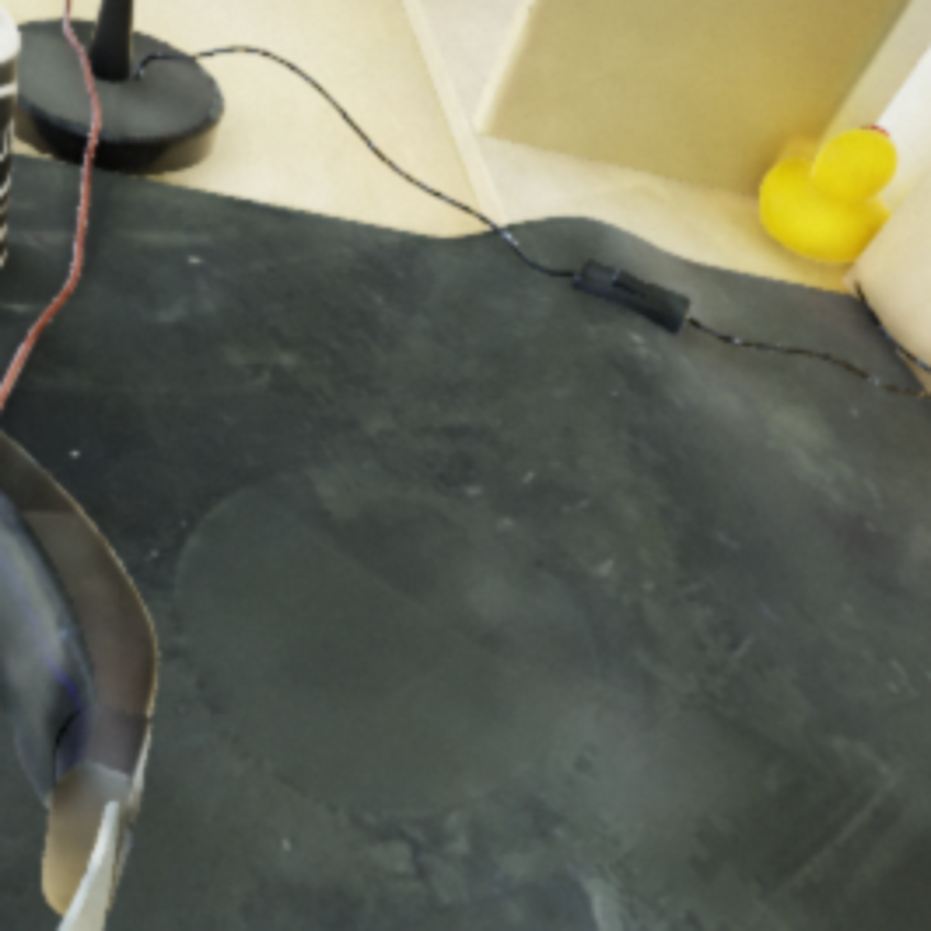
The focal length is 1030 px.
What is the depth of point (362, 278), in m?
0.495
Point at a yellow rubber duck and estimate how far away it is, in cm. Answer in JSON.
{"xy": [841, 208], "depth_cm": 61.4}
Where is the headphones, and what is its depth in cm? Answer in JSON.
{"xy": [68, 614], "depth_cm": 16.0}
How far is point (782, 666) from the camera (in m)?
0.376
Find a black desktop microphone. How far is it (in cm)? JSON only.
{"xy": [169, 113], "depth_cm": 51.1}
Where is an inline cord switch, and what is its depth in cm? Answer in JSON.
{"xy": [596, 278], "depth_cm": 50.2}
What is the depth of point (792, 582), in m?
0.409
